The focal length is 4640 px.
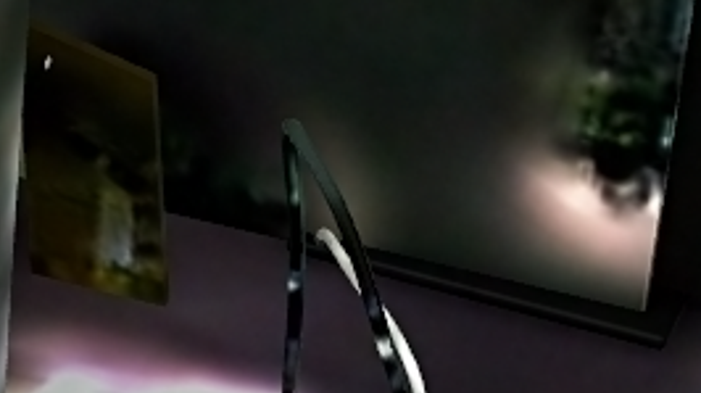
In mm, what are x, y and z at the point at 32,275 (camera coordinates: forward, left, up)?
(2547, 174, -43)

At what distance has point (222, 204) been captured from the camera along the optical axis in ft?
8.505

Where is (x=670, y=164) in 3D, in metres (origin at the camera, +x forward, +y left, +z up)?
(2.521, -0.174, 0.017)

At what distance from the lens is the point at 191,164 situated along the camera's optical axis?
2.584 m

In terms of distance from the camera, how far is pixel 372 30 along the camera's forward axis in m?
2.504

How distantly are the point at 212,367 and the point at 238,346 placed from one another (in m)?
0.025

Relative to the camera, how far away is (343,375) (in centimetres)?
249.7

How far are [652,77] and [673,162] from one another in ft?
0.222

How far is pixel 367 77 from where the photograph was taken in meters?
2.521

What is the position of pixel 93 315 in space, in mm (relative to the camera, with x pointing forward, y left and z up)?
(2522, 140, -65)

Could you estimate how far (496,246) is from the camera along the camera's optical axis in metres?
2.557

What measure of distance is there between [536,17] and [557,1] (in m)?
0.016

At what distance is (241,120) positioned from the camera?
2559 mm

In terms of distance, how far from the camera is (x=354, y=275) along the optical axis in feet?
7.428

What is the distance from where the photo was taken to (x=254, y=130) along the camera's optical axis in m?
2.560
